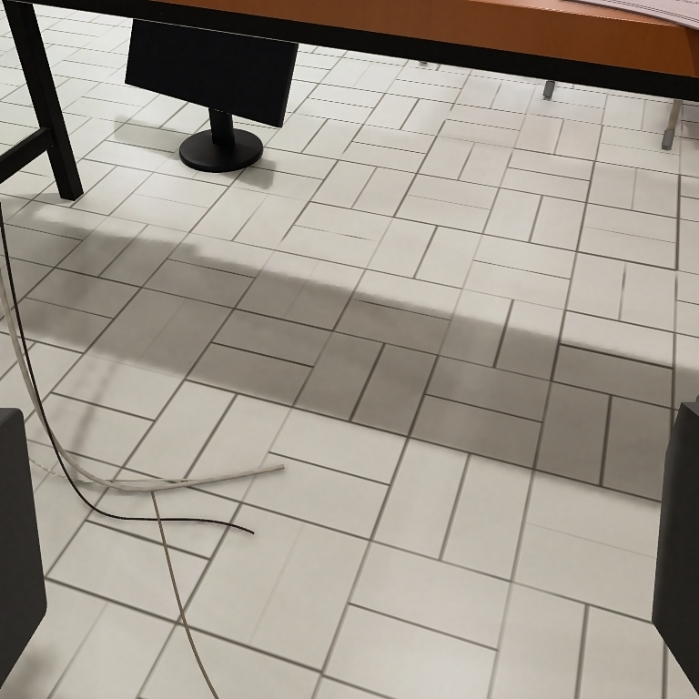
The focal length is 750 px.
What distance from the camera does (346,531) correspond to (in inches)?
42.25

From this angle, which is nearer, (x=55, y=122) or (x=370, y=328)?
(x=370, y=328)

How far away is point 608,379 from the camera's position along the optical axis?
51.16 inches

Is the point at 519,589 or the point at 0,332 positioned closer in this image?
the point at 519,589

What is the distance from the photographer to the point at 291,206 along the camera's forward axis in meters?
1.70

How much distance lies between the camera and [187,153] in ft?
6.05

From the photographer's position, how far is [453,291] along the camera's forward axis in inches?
58.04

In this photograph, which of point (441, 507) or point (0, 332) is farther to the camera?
point (0, 332)

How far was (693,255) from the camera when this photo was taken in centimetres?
156.7

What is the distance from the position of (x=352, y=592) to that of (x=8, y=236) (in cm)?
110.7

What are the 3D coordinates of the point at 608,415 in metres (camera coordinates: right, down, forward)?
(0.427, 0.109, 1.238)

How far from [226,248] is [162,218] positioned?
0.19m

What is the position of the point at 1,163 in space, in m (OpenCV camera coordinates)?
(-0.686, -0.367, 1.480)

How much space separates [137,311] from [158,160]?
579 mm

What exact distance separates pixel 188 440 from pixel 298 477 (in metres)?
0.19

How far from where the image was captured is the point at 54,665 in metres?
0.93

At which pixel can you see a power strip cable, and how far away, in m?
(126, 488), 1.104 m

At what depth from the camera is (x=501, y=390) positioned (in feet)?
4.19
